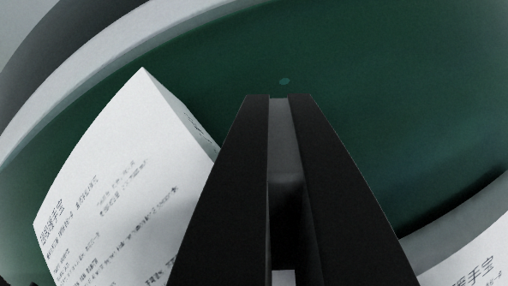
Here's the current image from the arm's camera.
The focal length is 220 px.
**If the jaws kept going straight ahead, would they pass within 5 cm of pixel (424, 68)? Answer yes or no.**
no

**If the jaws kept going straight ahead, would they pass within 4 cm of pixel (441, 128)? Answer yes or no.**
no

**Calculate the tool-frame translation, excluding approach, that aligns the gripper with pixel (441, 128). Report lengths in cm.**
9.6 cm to the right, then 1.1 cm down

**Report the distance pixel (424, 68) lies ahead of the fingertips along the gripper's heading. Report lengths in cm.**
6.1 cm

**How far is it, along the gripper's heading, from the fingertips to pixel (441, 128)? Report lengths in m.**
0.033 m

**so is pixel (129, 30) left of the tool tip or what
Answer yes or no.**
yes

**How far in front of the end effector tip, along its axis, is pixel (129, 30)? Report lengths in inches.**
4.0 in

